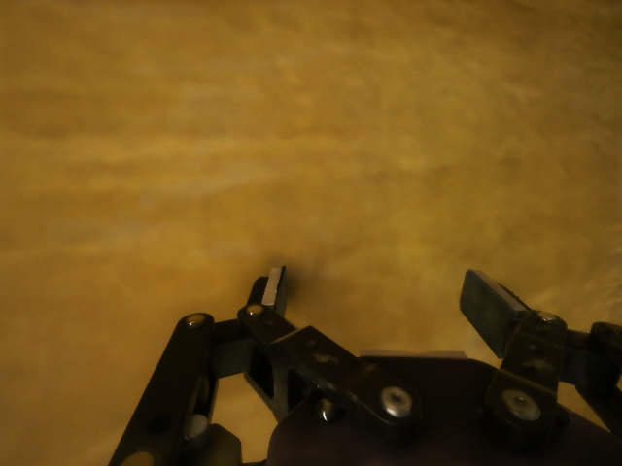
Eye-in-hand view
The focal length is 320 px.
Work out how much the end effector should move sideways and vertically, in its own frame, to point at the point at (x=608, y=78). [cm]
Right by 21.5 cm; up by 11.2 cm
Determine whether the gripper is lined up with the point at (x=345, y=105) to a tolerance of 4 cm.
No
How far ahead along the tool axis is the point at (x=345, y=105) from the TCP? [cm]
Approx. 2.9 cm
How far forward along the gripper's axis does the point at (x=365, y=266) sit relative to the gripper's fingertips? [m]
Approx. 0.012 m
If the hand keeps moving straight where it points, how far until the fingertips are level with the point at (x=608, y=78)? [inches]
Approx. 5.7 in
